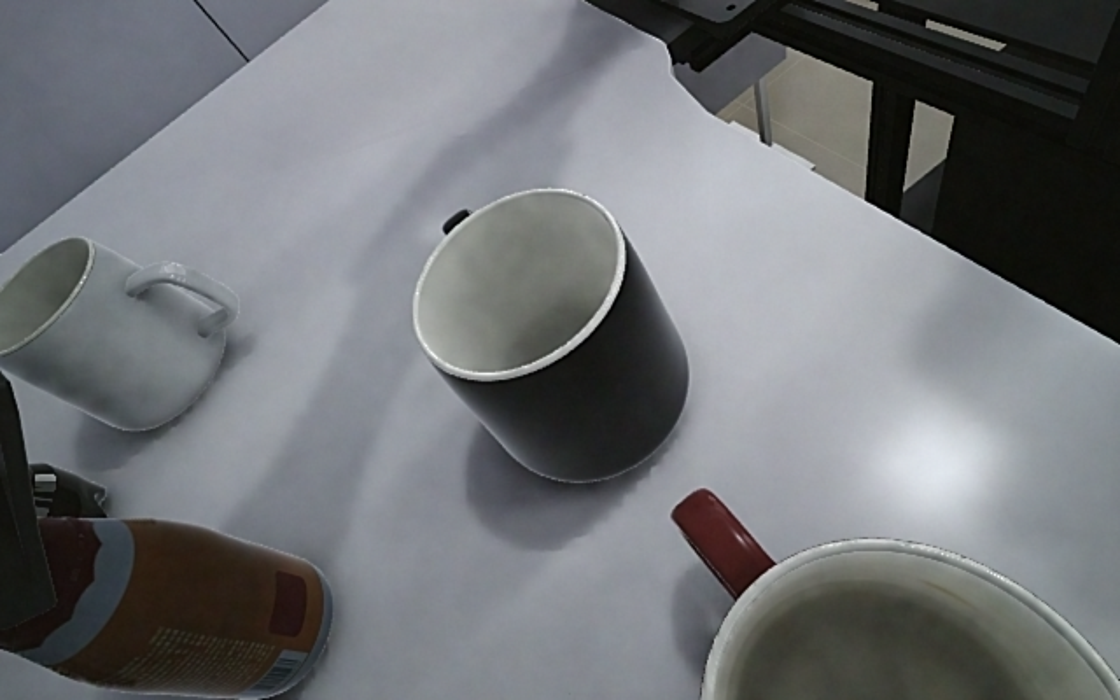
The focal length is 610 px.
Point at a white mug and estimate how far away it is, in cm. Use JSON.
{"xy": [123, 322], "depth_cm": 34.1}
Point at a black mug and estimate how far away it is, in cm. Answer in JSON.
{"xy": [574, 317], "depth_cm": 30.3}
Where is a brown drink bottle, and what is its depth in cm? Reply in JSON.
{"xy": [137, 629], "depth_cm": 19.8}
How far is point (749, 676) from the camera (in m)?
0.200
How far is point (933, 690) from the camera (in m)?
0.185
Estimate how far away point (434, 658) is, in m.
0.250
